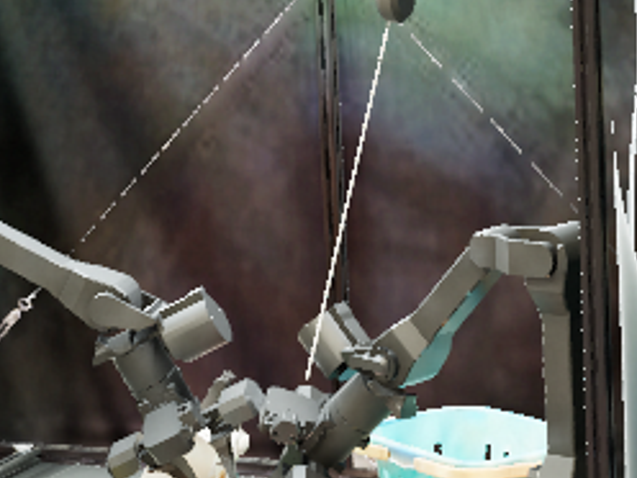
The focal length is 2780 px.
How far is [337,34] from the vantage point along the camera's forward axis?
3306 mm

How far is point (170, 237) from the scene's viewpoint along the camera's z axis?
11.326 feet

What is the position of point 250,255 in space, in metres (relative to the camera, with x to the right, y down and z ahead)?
(-0.083, 0.020, 3.410)

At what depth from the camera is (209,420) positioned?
3.103m

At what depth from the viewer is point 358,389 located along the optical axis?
296.7 centimetres

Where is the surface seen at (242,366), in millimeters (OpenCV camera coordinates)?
(-94, 157, 3442)

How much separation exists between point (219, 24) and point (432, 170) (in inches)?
12.70

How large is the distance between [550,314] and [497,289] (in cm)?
49.5

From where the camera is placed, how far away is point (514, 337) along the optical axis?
3.280m

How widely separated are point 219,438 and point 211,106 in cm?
48.8

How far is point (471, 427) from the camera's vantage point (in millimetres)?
3190

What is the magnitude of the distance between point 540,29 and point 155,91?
20.21 inches

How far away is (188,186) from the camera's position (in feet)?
11.248

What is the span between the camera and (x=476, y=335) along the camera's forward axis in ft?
10.828

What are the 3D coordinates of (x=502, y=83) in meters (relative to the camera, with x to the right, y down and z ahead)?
(0.214, -0.181, 3.229)

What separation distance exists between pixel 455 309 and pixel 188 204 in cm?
65.1

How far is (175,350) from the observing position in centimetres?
306.4
